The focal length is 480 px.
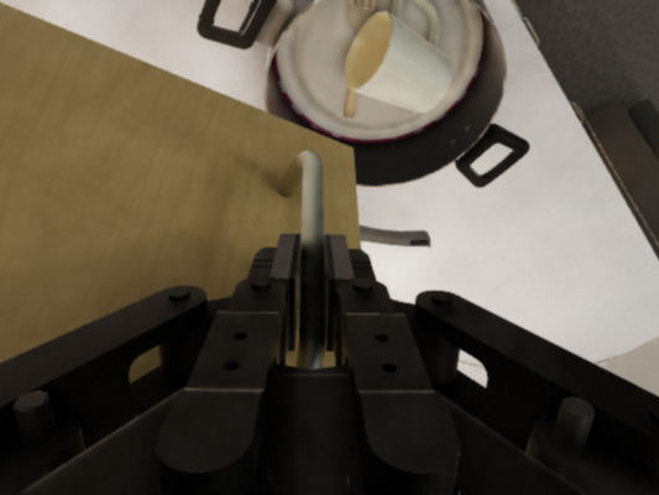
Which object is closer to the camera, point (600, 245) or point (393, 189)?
point (393, 189)

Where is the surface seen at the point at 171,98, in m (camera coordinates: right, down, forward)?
(-0.069, -0.065, 0.210)

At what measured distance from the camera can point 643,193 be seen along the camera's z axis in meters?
1.418

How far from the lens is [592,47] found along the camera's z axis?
1.488 m

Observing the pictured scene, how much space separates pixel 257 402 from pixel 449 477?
0.027 metres

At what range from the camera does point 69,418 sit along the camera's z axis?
0.276 feet

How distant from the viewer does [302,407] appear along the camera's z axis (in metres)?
0.079

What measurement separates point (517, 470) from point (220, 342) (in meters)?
0.051

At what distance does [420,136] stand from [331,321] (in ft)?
1.717

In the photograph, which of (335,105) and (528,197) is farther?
(528,197)

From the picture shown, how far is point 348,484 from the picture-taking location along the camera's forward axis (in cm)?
6.5

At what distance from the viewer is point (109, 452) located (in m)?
0.069

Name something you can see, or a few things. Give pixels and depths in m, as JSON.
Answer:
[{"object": "mug", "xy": [414, 84], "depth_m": 0.477}, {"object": "frying pan", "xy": [407, 235], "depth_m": 0.722}, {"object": "black pot", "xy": [474, 110], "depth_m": 0.552}]

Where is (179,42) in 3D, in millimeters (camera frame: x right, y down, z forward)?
(-170, -232, 550)

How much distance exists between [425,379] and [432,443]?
1.7cm

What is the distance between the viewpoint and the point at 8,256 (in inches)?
5.49

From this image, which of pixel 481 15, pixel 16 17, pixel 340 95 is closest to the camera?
pixel 16 17

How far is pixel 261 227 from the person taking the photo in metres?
0.193
